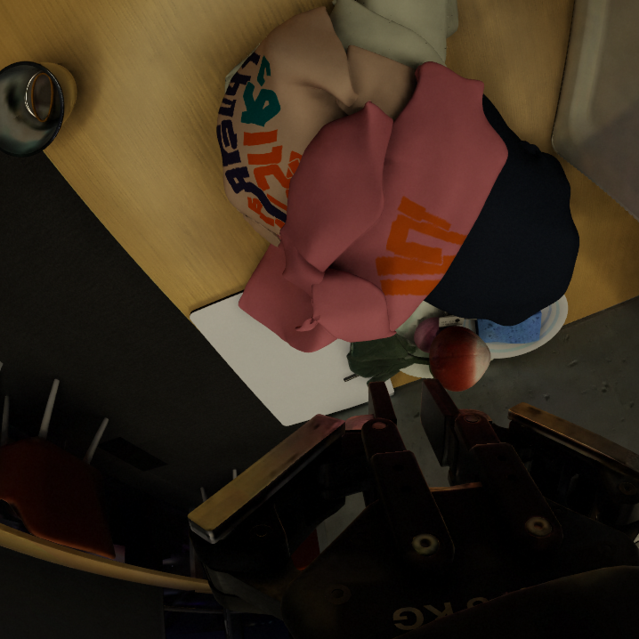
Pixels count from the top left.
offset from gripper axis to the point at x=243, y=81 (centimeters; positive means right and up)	(-9, 18)
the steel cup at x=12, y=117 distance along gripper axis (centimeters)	10
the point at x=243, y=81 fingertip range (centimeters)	22
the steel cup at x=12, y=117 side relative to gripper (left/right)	left
